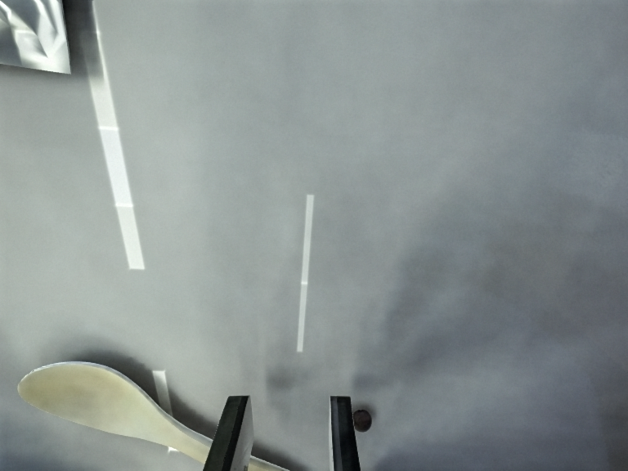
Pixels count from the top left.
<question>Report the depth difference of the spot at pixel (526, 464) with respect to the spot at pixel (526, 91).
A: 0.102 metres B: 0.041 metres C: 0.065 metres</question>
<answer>C: 0.065 metres</answer>
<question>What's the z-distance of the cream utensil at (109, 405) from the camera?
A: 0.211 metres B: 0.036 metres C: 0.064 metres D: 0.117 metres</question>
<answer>D: 0.117 metres</answer>
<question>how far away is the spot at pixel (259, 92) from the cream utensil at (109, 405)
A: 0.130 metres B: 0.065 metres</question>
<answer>A: 0.130 metres</answer>
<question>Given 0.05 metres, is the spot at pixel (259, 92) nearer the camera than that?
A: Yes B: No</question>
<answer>B: No</answer>
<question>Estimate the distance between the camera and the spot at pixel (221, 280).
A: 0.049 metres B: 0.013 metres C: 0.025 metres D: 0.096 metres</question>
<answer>D: 0.096 metres</answer>
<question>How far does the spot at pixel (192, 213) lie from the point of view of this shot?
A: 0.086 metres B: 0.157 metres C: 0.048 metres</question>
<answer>A: 0.086 metres</answer>
